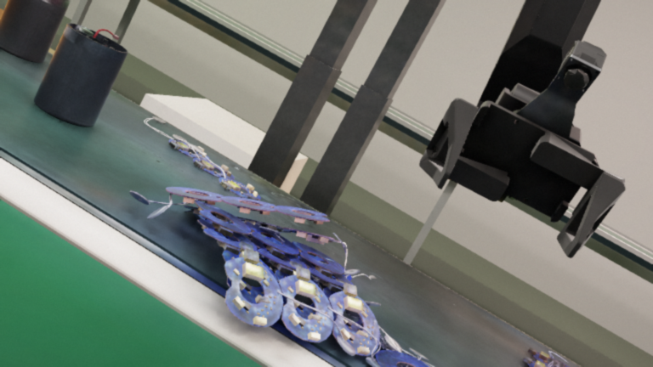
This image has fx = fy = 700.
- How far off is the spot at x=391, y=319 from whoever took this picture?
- 59.4 cm
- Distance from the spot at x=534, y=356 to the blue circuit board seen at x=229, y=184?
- 35.5 cm
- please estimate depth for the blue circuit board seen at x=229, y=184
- 71.2 cm
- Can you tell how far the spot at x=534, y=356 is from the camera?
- 70.5 cm
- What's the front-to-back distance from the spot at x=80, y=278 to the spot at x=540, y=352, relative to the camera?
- 32.4 cm
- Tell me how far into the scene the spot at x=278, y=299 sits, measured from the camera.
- 46.0 cm
